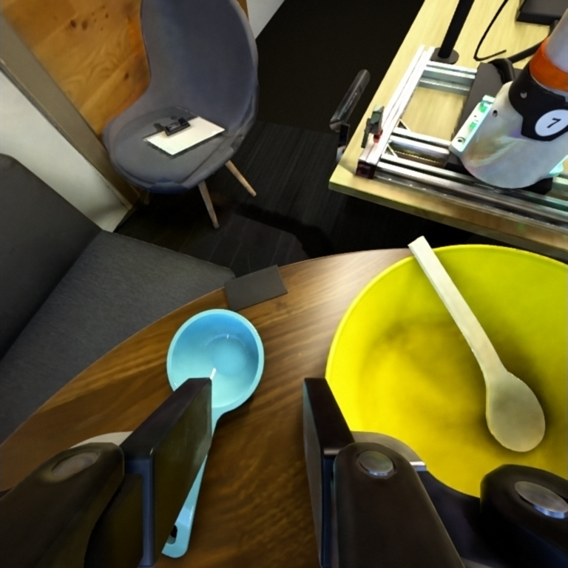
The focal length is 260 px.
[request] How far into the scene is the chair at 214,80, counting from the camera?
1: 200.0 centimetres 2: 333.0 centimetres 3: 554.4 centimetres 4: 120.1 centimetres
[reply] 4
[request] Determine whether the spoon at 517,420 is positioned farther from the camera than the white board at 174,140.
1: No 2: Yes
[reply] 1
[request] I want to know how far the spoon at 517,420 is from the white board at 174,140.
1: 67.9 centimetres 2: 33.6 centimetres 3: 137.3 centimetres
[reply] 3
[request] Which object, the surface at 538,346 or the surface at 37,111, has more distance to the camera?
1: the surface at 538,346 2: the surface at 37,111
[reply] 2
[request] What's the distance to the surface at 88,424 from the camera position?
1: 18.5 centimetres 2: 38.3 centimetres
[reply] 1
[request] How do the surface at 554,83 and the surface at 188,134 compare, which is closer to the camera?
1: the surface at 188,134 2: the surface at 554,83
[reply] 2
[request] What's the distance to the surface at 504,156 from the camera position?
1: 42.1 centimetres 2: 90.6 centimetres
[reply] 1
